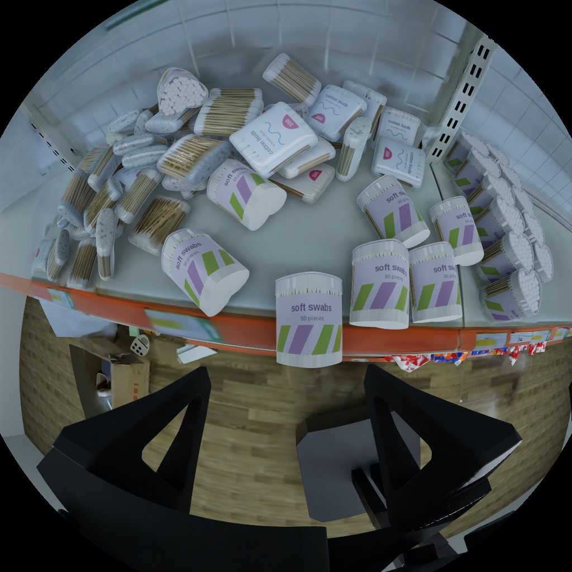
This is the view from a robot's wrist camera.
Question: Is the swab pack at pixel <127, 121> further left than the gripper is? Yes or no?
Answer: Yes

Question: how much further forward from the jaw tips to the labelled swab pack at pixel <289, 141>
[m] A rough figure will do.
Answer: The labelled swab pack at pixel <289, 141> is 0.15 meters ahead.

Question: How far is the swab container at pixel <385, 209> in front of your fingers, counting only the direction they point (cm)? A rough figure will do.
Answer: 15 centimeters or so.

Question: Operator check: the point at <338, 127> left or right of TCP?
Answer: Right.

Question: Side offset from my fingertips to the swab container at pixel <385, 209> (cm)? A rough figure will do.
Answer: Just about 10 centimeters right.

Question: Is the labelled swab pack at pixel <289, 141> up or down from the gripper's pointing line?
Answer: In the gripper frame, pointing straight at the labelled swab pack at pixel <289, 141> requires the gripper to move up.

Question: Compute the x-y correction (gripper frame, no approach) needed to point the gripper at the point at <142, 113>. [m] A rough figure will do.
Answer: The in-plane displacement from the gripper axis to the point at <142, 113> amounts to 0.20 meters left and 0.24 meters up.

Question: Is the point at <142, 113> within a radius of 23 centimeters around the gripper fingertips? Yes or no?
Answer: No

